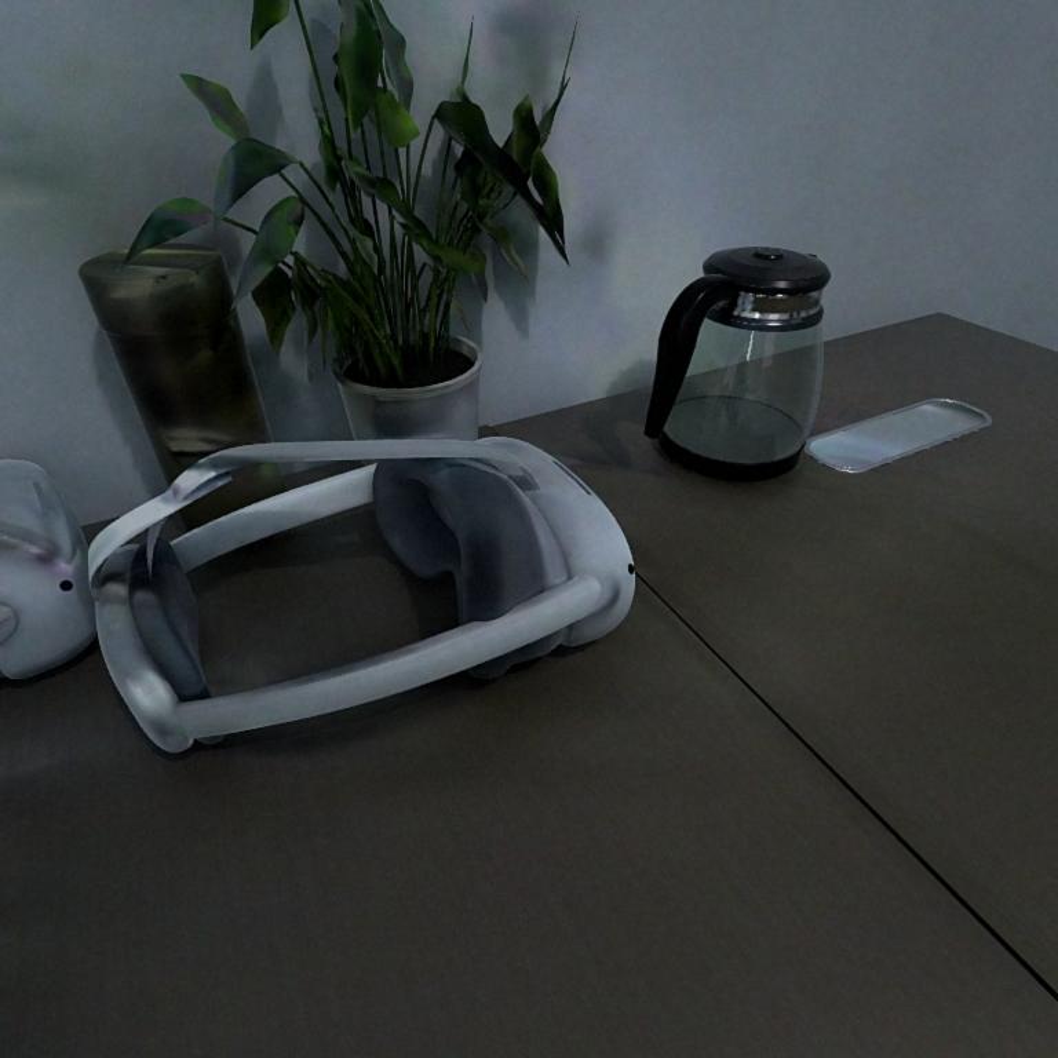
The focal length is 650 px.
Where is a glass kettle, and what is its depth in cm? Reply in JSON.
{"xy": [763, 347], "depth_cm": 50.1}
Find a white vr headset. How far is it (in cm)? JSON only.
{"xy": [473, 529], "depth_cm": 34.4}
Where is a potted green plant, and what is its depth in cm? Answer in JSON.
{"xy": [444, 394], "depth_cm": 46.8}
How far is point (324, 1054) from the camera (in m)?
0.252
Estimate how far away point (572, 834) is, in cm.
32.1
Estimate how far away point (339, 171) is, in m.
0.388
